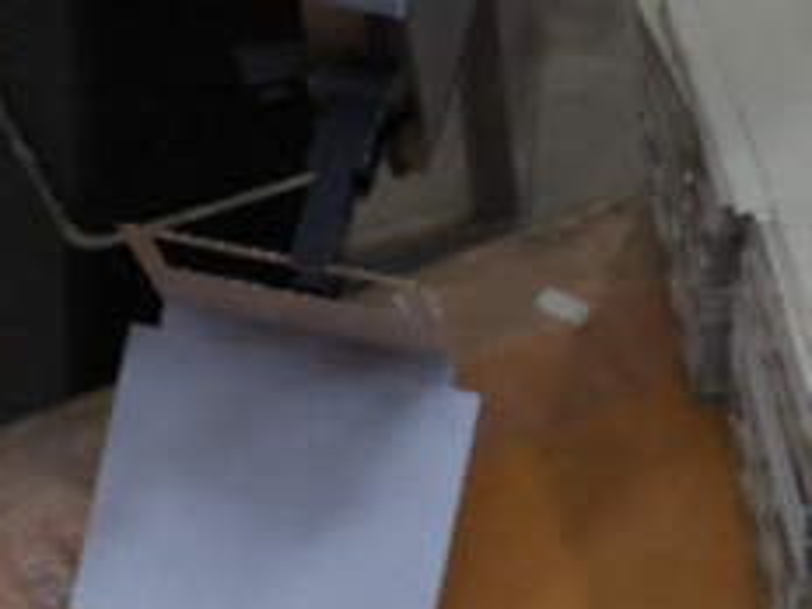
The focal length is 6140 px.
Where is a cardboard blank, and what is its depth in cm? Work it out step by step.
Position in the image: (320, 533)
Endpoints: (105, 438), (457, 510)
Apparent size = sqrt((457 - 105)**2 + (510 - 438)**2) = 359 px
Actual size ~ 15.7 cm
Depth = focal length * actual size / apparent size = 6140 * 15.7 / 359 = 268.5 cm
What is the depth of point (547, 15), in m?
4.258
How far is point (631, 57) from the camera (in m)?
4.229
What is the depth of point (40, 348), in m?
3.249
